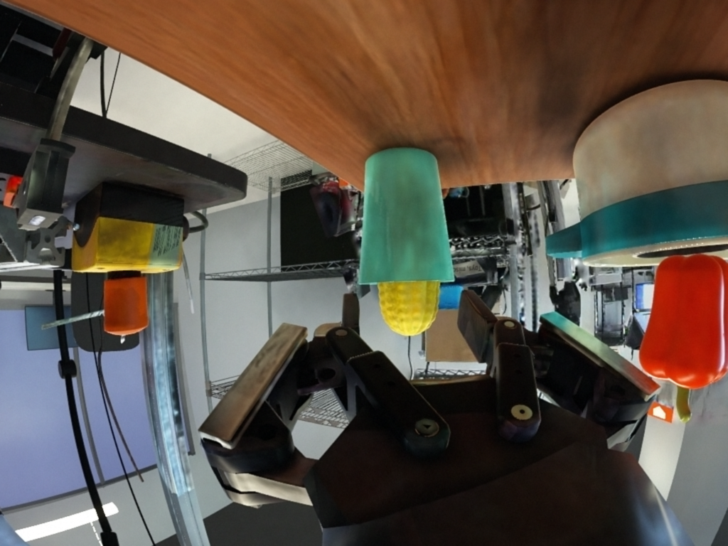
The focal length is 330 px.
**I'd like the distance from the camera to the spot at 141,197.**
That's 19.1 centimeters.

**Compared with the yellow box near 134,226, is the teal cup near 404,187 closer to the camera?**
yep

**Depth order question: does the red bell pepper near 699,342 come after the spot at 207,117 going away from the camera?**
nope

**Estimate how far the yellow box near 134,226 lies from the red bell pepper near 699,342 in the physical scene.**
About 31.4 centimeters apart.

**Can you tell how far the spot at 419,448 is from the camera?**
About 6.7 centimeters from the camera.

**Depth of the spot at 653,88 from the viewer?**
That's 7.1 centimeters.

